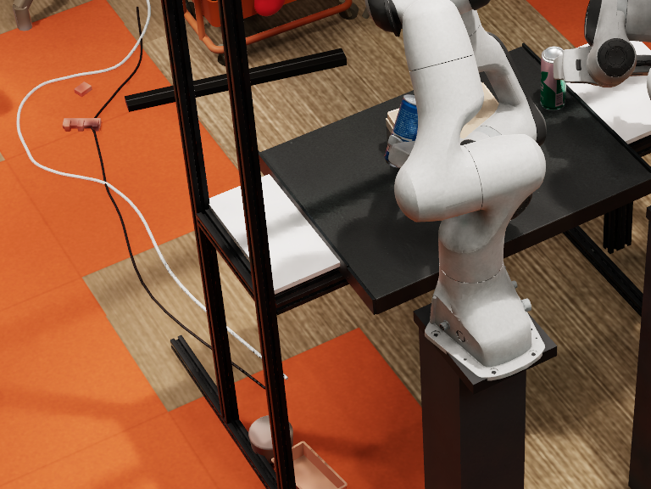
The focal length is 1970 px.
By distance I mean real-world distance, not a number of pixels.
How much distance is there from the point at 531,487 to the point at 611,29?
110.8 centimetres

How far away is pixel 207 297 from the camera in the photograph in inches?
162.84

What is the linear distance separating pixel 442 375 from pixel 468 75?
2.008ft

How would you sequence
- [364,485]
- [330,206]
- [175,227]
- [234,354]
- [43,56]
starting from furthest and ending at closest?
[43,56]
[175,227]
[234,354]
[364,485]
[330,206]

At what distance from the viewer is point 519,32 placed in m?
5.358

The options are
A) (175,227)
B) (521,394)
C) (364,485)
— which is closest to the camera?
(521,394)

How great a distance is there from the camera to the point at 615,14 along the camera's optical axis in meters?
3.657

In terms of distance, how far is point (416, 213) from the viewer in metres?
3.192

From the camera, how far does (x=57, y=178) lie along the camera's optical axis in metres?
5.049

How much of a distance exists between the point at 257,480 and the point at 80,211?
997mm

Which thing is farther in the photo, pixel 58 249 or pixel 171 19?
pixel 58 249

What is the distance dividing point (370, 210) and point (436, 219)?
67.5cm

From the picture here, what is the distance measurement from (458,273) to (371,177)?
26.04 inches

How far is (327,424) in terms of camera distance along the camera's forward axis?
441.3 cm

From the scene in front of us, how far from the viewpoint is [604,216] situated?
464.4 centimetres

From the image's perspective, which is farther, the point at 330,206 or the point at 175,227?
the point at 175,227

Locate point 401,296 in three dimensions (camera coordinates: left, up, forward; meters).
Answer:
(-0.144, -0.099, 3.742)

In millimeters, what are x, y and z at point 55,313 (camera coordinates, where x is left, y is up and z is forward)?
(647, -165, 4708)

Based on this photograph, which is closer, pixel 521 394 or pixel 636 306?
pixel 521 394

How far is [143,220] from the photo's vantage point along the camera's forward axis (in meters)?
4.909

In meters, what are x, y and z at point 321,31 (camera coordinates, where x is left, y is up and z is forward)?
(0.010, 0.585, 5.412)

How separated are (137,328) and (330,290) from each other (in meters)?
0.953

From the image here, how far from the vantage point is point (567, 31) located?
5.349 metres
